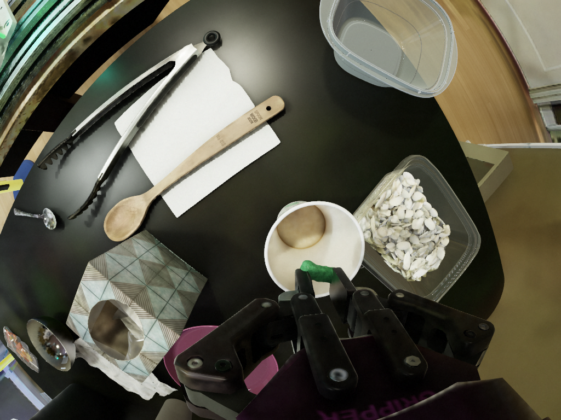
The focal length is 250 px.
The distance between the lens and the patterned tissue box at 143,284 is 0.218 meters.
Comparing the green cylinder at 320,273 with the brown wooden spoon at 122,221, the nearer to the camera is the green cylinder.
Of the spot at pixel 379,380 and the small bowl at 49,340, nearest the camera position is the spot at pixel 379,380.
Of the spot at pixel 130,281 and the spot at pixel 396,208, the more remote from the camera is the spot at pixel 396,208.
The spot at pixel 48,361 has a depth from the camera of 0.288 meters.
